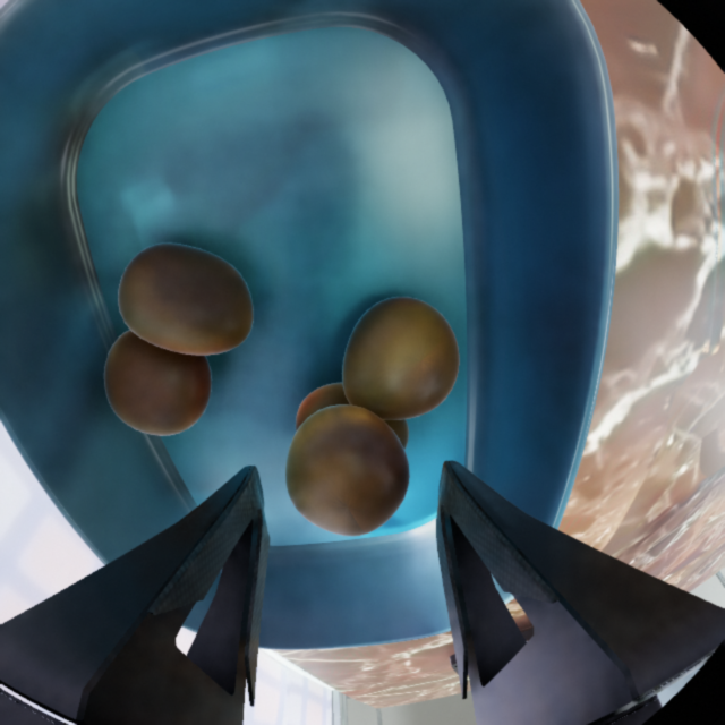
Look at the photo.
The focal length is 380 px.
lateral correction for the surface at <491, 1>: right
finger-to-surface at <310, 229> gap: 8 cm
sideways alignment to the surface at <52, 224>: left by 10 cm
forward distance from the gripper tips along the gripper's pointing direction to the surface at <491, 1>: 1 cm
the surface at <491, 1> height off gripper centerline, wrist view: up by 12 cm
